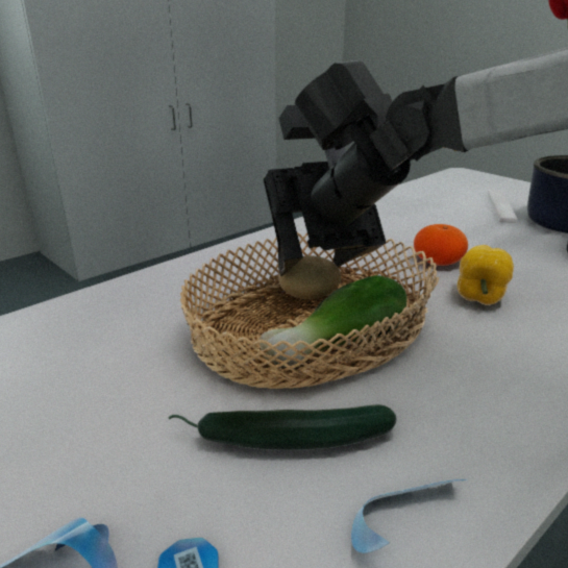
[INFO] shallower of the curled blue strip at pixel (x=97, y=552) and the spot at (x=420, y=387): The curled blue strip at pixel (x=97, y=552).
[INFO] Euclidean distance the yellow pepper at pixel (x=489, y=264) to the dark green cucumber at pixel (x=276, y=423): 357 millimetres.
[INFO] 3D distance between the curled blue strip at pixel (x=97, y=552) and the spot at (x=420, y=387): 331 millimetres.
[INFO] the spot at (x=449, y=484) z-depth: 420 millimetres.
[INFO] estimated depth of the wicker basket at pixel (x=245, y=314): 648 millimetres.
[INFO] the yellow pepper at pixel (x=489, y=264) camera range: 652 millimetres.
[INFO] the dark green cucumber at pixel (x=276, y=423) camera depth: 439 millimetres.
